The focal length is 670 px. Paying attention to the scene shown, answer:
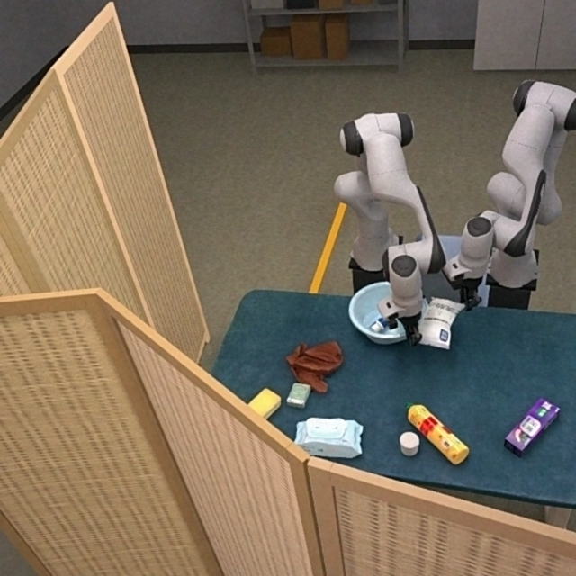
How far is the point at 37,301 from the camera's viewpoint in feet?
3.932

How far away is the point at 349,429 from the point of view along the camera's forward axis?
193.5 cm

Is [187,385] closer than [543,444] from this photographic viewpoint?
Yes

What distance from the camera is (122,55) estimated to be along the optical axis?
237.0 centimetres

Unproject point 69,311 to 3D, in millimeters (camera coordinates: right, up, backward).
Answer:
(-400, -44, -1226)

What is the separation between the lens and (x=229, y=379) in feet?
7.235

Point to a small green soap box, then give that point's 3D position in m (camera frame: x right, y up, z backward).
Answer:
[303,391], at (0.049, -0.326, -2.101)

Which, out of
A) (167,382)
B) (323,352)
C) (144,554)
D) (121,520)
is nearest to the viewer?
(167,382)

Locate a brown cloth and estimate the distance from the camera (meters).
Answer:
(310, 370), 2.156 meters

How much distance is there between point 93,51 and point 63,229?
625 millimetres

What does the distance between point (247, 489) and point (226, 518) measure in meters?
0.318

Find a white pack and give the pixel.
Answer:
[445,312]

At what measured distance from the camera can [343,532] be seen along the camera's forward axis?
993 millimetres

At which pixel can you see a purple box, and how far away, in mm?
[524, 434], 1883 mm

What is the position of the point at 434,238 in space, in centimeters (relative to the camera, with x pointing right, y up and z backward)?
(41.8, 14.0, -191.4)

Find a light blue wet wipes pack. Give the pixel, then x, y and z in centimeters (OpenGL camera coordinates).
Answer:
(326, 439), at (11.0, -43.5, -191.8)

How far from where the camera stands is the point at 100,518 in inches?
68.26

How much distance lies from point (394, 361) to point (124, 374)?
1.081 metres

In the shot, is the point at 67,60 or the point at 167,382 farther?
the point at 67,60

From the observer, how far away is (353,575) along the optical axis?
108.6cm

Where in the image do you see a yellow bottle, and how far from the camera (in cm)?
(437, 434), 189.5 cm

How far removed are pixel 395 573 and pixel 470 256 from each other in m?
1.132

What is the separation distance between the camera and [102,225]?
2.230m
